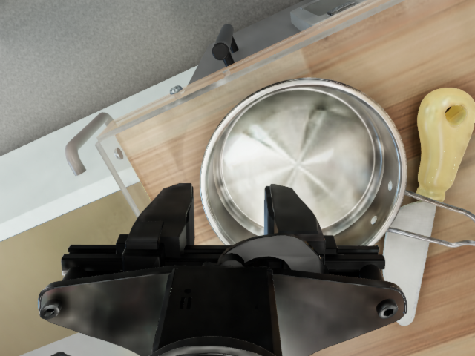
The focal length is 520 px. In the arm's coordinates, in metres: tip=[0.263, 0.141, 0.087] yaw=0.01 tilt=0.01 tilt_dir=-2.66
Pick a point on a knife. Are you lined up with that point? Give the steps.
Knife: at (442, 146)
Where the gripper would land: (231, 153)
Offset right in the image ≈ 0.100 m
Offset up in the image ≈ 0.009 m
Image right, in the arm's axes = (cos(yaw), sin(yaw)) = (cos(0.01), sin(0.01)) = (1.000, 0.010)
Image up, in the arm's axes = (-sin(yaw), cos(yaw)) = (-0.010, 1.000)
Move = offset right × image right + offset up × image up = 0.100 × (1.000, 0.010) + 0.009 × (-0.010, 1.000) = (0.100, 0.010) m
New position = tip + move = (0.263, 0.141) + (0.100, 0.010) = (0.363, 0.151) m
Length of the move = √(0.100² + 0.010²) = 0.100 m
Lined up (within 0.02 m)? 0.100 ≥ 0.02, so no
